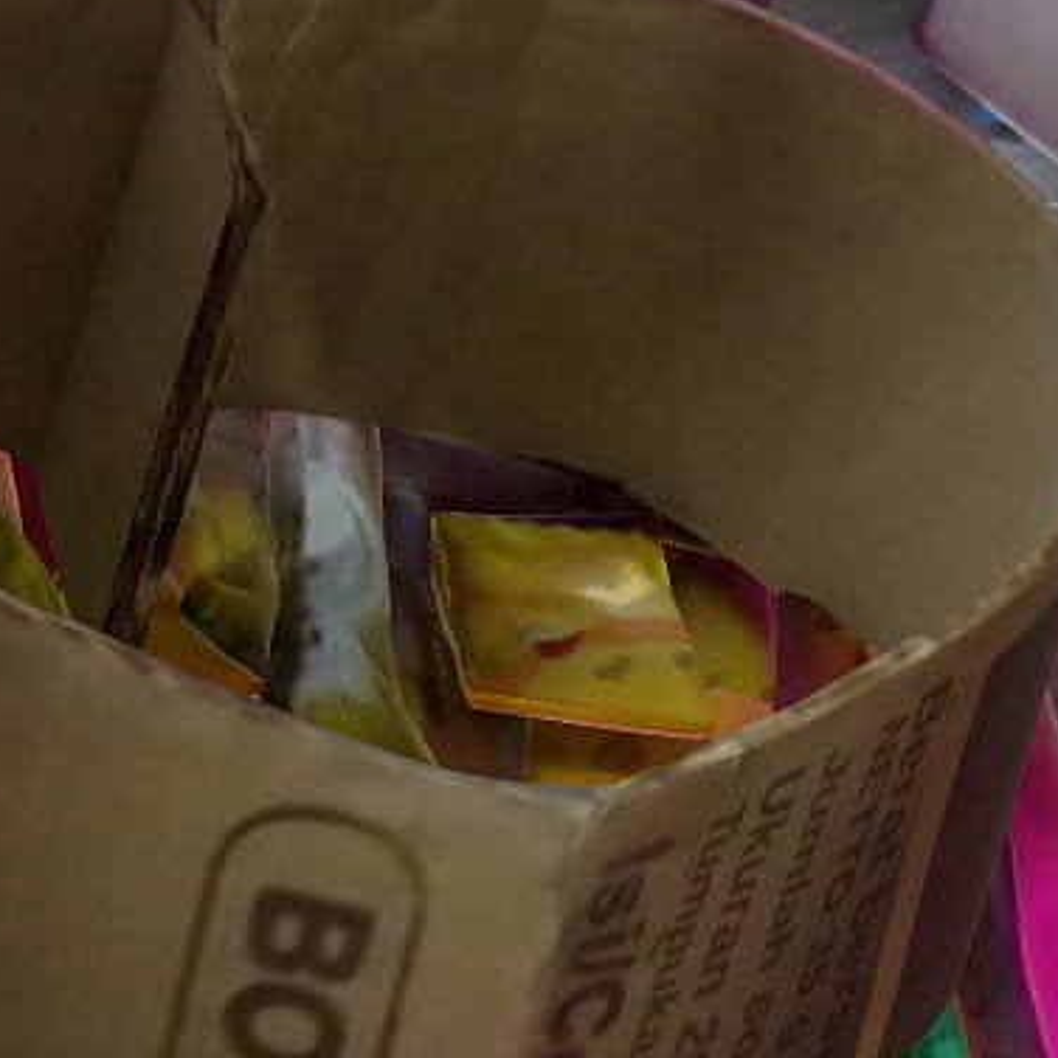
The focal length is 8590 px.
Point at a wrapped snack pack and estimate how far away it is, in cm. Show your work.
Position in the image: (538, 620)
Edges: (442, 624), (683, 624)
Size in the image = 683 − 442 = 241 px
True size ≈ 2.7 cm
Distance = focal length × true size ÷ size in the image = 8590 × 2.7 ÷ 241 = 96.2 cm
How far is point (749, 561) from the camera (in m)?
0.98
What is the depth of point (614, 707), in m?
0.95
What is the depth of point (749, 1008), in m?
0.85
